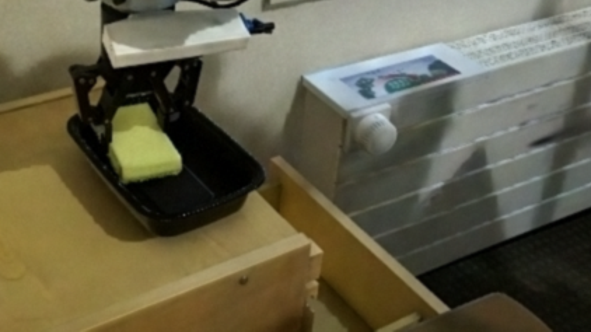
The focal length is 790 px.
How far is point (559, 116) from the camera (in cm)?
153.0
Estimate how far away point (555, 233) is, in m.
1.931
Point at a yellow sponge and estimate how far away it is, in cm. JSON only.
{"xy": [150, 149], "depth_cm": 83.8}
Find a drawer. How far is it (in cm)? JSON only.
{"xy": [307, 313], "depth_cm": 84.0}
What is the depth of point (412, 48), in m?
1.437
